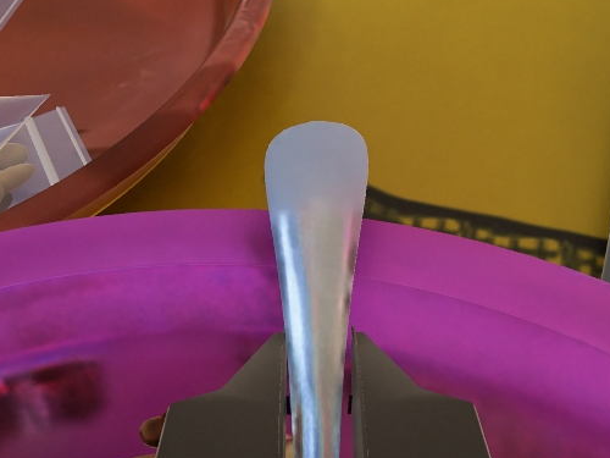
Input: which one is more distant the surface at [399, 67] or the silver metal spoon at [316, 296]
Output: The surface at [399, 67].
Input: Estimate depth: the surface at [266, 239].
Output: 5.7 in.
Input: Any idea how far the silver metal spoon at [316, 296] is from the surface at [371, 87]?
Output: 6.4 in.
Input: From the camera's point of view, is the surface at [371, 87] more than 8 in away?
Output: Yep.
